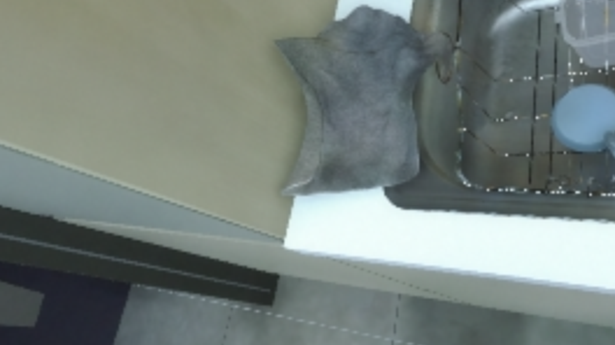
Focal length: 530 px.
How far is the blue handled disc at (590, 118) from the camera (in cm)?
61.7
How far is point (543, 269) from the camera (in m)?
0.486
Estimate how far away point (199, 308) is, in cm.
181.3
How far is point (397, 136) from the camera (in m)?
0.605
